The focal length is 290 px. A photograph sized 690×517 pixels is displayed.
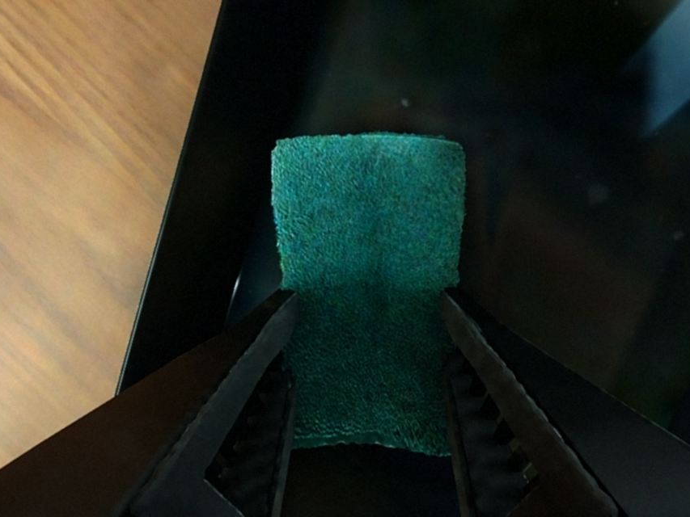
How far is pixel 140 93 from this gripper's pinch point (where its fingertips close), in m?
0.13

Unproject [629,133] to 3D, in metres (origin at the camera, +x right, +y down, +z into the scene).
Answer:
(0.098, -0.043, 0.094)

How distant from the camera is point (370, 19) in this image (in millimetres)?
106

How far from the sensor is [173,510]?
0.04 meters

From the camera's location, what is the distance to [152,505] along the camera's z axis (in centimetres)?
3.4

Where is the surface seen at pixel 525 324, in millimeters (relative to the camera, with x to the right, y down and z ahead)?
(67, 24, 104)

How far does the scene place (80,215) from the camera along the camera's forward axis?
142 mm

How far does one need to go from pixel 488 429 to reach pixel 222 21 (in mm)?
126

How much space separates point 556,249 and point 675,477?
85mm

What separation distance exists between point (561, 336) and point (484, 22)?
116mm

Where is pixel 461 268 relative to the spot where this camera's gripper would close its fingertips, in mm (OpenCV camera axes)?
(35, -7, 6)

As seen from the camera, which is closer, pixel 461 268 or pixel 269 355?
pixel 269 355

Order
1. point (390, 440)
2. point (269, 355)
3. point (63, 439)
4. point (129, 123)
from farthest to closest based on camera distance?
point (129, 123)
point (390, 440)
point (269, 355)
point (63, 439)

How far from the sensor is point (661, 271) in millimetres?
95

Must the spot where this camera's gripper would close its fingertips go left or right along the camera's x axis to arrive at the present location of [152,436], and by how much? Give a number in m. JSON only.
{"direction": "left", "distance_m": 0.033}

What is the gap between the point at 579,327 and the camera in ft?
0.33

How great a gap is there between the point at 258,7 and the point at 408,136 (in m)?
0.06

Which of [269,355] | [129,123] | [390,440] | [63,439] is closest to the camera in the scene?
[63,439]

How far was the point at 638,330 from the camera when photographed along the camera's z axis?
0.319ft

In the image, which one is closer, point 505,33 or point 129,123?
point 505,33

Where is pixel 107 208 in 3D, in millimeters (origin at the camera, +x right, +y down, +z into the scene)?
(-104, -22, 139)

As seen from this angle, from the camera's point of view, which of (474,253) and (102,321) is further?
(102,321)

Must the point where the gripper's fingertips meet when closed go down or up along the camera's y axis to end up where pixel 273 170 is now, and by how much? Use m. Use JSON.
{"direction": "up", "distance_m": 0.035}

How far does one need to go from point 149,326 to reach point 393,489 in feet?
0.33

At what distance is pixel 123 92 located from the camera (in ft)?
0.44

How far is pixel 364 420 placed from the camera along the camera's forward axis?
0.287 feet
